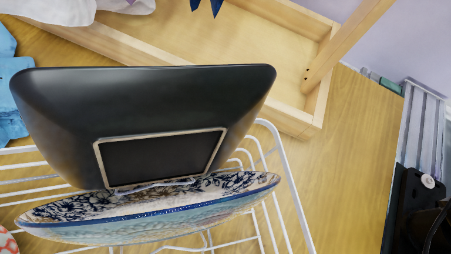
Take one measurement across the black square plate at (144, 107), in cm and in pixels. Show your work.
Actual size ≈ 17.6 cm
Edge pixels: (27, 129), (251, 125)
Size in the image = sqrt((251 - 27)^2 + (129 - 125)^2) = 224 px
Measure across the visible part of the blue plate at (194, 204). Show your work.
Actual size ≈ 15.5 cm
Edge pixels: (27, 231), (271, 194)
Size in the image = sqrt((271 - 27)^2 + (231 - 194)^2) = 247 px
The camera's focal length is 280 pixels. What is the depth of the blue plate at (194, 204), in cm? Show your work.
Depth = focal length * actual size / size in the image = 280 * 15.5 / 247 = 17.6 cm
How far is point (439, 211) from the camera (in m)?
0.372
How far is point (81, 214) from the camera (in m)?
0.269
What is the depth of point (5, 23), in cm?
41.9
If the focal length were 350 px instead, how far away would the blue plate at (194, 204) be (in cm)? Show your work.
Depth = focal length * actual size / size in the image = 350 * 15.5 / 247 = 22.0 cm
